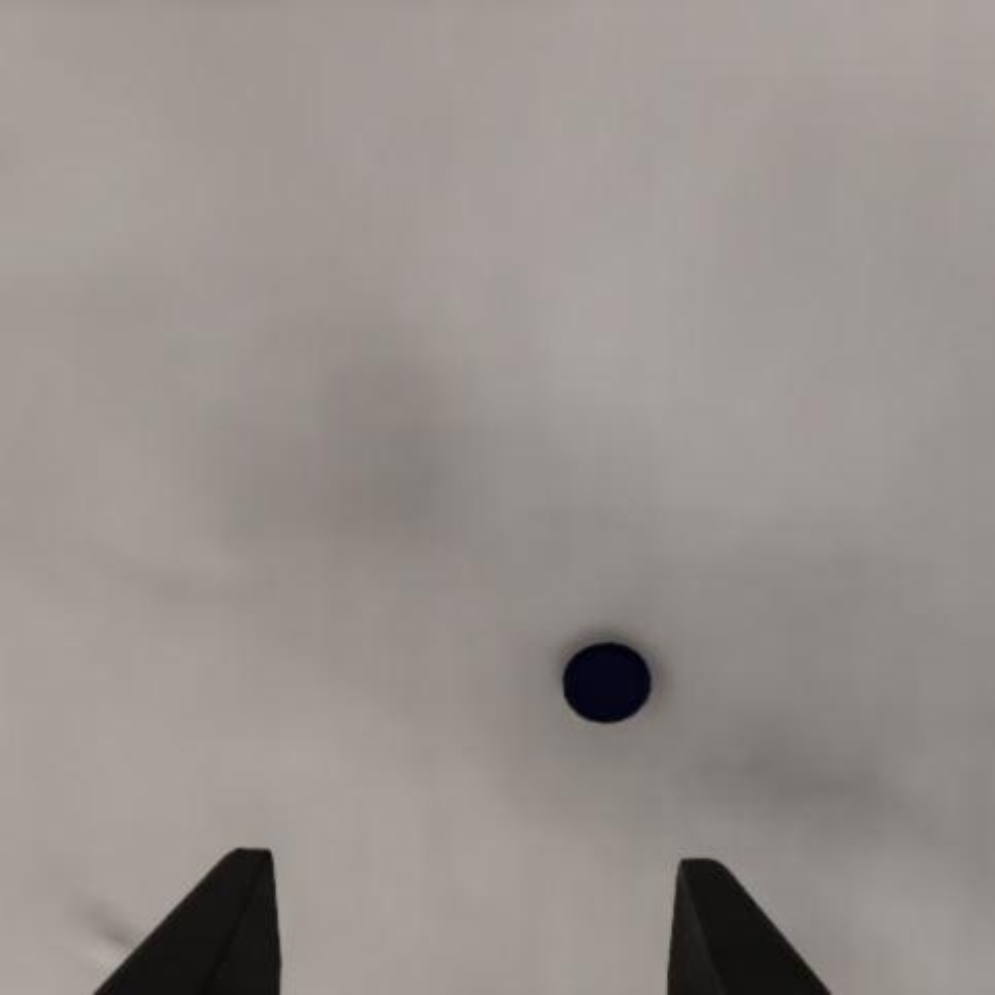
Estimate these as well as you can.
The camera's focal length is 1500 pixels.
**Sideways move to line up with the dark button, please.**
1.3 cm right

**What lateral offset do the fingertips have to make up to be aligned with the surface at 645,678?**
1.6 cm right

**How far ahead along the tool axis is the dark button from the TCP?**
4.1 cm

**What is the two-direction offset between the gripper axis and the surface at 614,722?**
1.3 cm right and 1.2 cm down

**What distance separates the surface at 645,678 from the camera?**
15.1 cm

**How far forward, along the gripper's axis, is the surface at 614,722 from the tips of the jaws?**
4.0 cm

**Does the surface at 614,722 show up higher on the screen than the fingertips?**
yes

